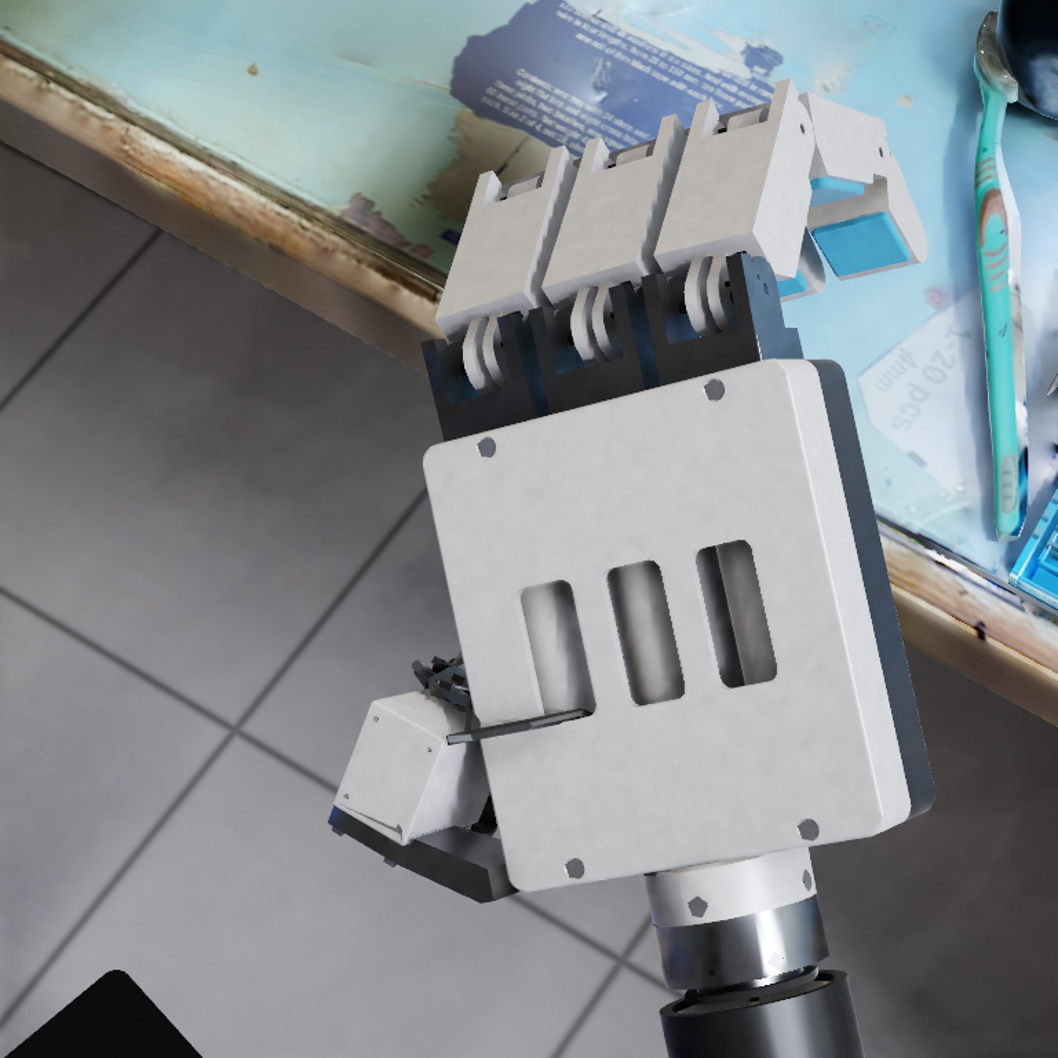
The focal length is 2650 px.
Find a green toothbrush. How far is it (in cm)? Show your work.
Pixel: (989, 225)
Edges: (979, 276), (1019, 275)
Size in the image = √((1019 - 979)² + (276 - 275)²) = 40 px
Physical size ≈ 1.2 cm
Depth = focal length × physical size / size in the image = 2650 × 1.2 / 40 = 79.5 cm
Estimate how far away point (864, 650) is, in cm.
62.0
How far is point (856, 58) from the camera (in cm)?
85.3
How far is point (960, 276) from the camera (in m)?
0.805
